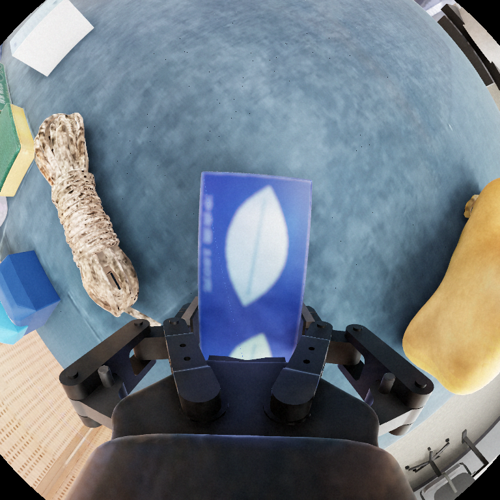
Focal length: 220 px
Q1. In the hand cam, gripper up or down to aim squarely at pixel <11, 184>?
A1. Up.

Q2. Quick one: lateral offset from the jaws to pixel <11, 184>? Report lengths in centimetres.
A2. 26.6cm left.

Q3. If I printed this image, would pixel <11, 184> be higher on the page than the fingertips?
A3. Yes.

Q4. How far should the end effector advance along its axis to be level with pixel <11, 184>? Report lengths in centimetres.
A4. Around 0.5cm.

